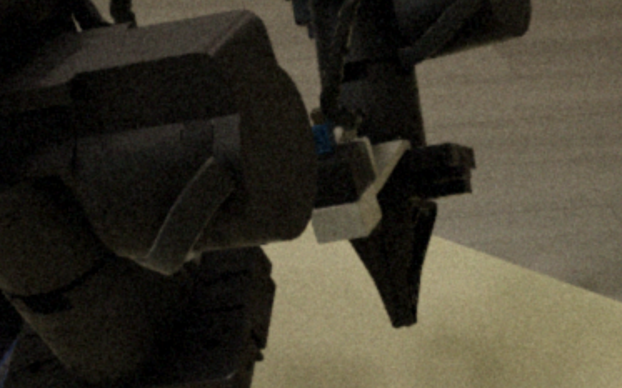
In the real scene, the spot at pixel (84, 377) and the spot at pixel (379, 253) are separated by 0.343m, point to point.
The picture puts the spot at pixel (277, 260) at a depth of 1.073m.
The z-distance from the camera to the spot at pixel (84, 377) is 0.544m.
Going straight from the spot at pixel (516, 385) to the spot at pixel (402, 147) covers 0.201m.
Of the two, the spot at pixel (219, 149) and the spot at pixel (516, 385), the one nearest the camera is the spot at pixel (219, 149).
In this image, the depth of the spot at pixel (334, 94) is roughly 0.769m.
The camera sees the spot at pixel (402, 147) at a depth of 0.845m.
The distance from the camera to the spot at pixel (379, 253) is 0.863m.
